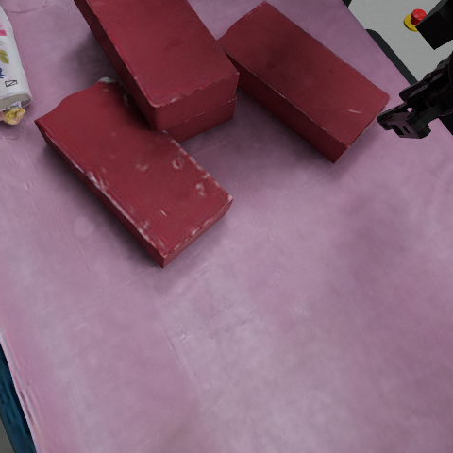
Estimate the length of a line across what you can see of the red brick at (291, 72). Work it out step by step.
True size: about 24.1 cm
Edges: (232, 25), (364, 131)
Apparent size = sqrt((364 - 232)^2 + (131 - 25)^2) = 169 px
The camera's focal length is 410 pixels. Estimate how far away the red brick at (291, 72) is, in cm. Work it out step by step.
Depth = focal length * true size / apparent size = 410 * 24.1 / 169 = 58.5 cm
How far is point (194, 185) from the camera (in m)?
0.491
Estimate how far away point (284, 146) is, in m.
0.583
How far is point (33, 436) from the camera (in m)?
0.434
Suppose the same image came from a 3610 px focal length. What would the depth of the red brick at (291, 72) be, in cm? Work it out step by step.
Depth = focal length * true size / apparent size = 3610 * 24.1 / 169 = 514.8 cm
